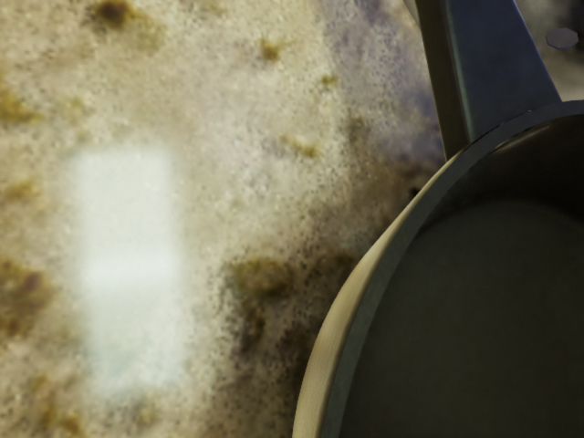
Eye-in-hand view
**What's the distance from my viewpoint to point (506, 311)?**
Approximately 5.4in.

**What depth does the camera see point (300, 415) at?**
Approximately 3.9in.

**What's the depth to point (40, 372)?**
Approximately 3.6in.

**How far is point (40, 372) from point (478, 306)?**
Approximately 3.8in.

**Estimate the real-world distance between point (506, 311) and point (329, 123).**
Approximately 2.6in.

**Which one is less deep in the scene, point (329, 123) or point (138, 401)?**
Point (138, 401).

